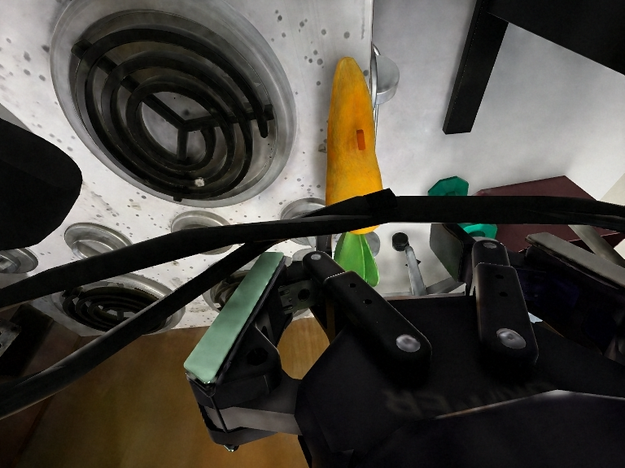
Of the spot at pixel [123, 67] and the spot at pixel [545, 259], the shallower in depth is the spot at pixel [545, 259].
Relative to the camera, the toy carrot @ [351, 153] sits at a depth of 16.6 cm.
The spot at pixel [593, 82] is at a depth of 72.6 cm.
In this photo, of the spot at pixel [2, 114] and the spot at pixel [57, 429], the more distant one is the spot at pixel [57, 429].
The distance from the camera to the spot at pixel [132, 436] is 30.9 cm.
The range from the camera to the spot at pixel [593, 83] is 72.7 cm.
